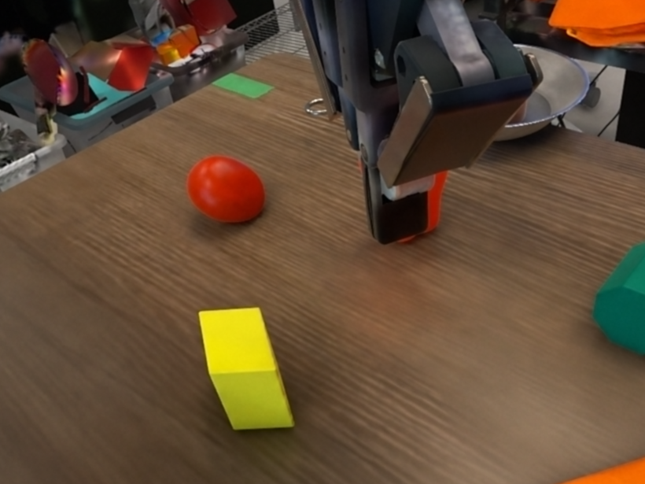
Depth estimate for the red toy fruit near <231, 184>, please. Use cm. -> 39.4 centimetres
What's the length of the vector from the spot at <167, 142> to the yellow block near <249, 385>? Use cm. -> 29.7 centimetres
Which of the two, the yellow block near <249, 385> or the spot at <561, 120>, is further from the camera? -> the spot at <561, 120>
